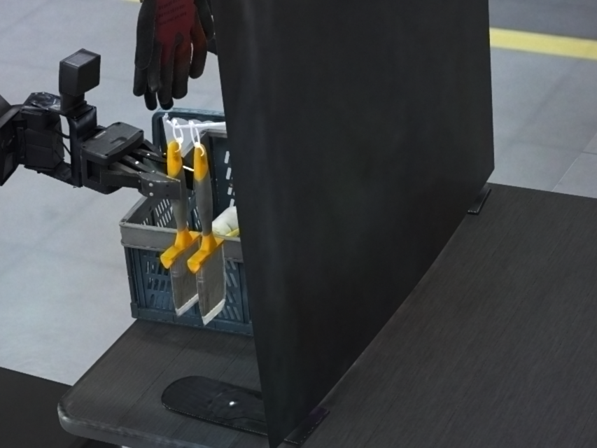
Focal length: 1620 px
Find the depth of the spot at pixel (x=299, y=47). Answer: 1.86 m.
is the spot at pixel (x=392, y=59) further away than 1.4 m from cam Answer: Yes
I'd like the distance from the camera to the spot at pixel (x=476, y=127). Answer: It's about 2.43 m away.
